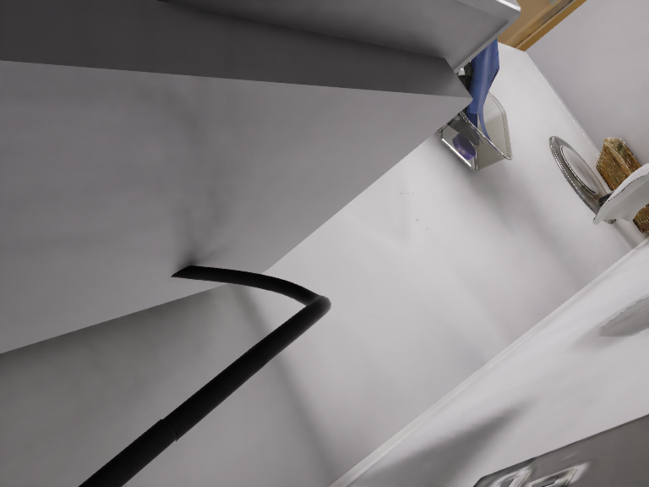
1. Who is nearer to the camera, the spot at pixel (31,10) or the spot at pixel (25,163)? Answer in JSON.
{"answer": "spot at pixel (31,10)"}
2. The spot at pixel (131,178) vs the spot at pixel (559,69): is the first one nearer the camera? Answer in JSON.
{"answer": true}
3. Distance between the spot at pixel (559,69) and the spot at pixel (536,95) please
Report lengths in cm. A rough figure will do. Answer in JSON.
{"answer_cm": 22}
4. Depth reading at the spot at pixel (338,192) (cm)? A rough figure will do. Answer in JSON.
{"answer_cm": 33}
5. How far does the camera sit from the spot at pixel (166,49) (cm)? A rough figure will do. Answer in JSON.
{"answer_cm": 15}
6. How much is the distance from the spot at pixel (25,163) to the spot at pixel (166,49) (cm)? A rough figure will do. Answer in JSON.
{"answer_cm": 4}
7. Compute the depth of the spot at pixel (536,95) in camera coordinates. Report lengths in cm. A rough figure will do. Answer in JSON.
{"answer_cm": 144}
